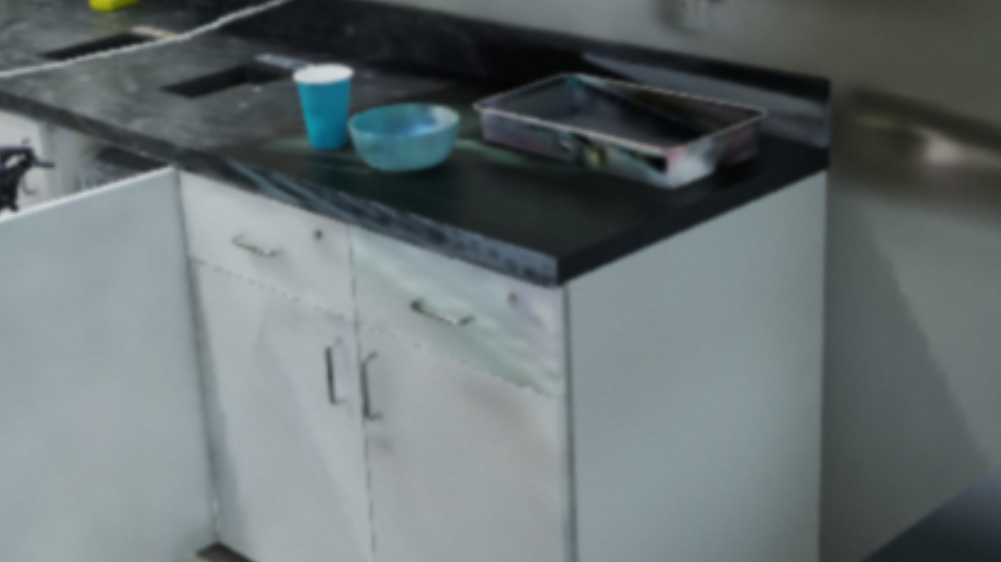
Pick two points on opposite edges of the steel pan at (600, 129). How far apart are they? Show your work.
Actual size ≈ 44.2 cm
Edges: (478, 103), (751, 155)
Size in pixels = sqrt((751 - 478)^2 + (155 - 103)^2) = 278 px
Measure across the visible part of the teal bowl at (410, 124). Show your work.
Actual size ≈ 15.6 cm
Edges: (353, 136), (456, 136)
Size in pixels = 456 - 353 = 103 px
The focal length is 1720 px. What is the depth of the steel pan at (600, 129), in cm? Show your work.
Distance from the camera = focal length * actual size / size in pixels = 1720 * 44.2 / 278 = 273.5 cm
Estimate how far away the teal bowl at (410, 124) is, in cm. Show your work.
Distance from the camera = focal length * actual size / size in pixels = 1720 * 15.6 / 103 = 260.5 cm
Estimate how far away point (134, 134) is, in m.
2.96
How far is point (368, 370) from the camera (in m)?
2.64
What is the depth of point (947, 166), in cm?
247.1
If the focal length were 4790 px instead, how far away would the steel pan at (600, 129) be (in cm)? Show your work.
Distance from the camera = focal length * actual size / size in pixels = 4790 * 44.2 / 278 = 761.6 cm
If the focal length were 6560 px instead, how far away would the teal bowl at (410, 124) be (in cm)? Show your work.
Distance from the camera = focal length * actual size / size in pixels = 6560 * 15.6 / 103 = 993.6 cm
